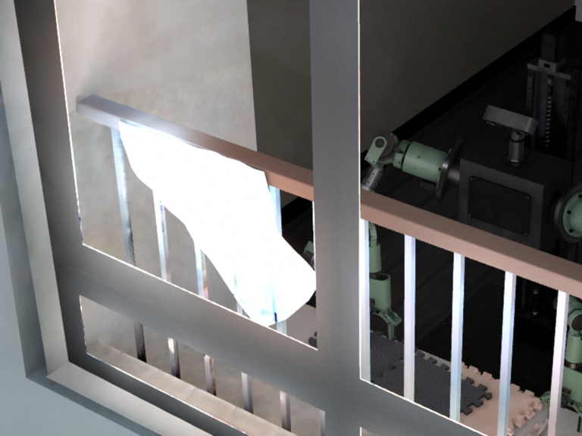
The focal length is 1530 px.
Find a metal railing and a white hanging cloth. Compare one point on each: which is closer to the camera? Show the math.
Metal railing: pixel (436, 232), depth ≈ 327.1 cm
White hanging cloth: pixel (217, 225), depth ≈ 371.0 cm
Comparison: 327.1 < 371.0
Closer to the camera: metal railing
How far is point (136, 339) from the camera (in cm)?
415.4
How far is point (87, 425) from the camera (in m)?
4.02
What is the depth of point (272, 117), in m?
5.84
